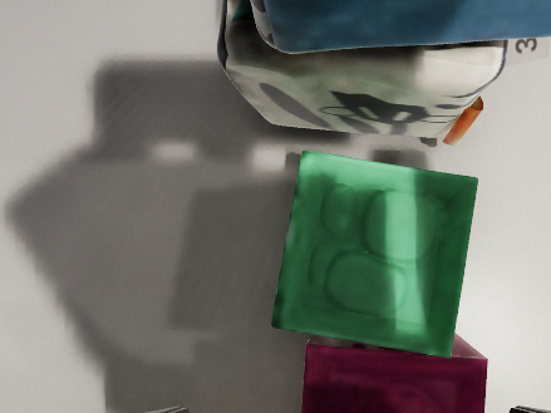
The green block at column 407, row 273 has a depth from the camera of six inches.
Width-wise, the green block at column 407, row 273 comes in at two inches.
